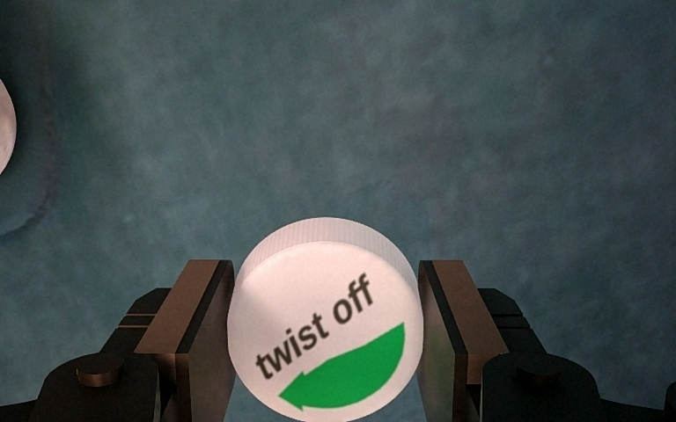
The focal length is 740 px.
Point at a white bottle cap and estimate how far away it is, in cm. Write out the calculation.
Location: (346, 311)
Opposite edges: (227, 319), (423, 319)
Size in the image = 423 - 227 = 196 px
True size ≈ 3.1 cm
Distance from the camera = focal length × true size / size in the image = 740 × 3.1 / 196 = 11.7 cm
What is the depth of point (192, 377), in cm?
9.1
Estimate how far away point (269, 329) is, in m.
0.12
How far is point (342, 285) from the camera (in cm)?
11.6
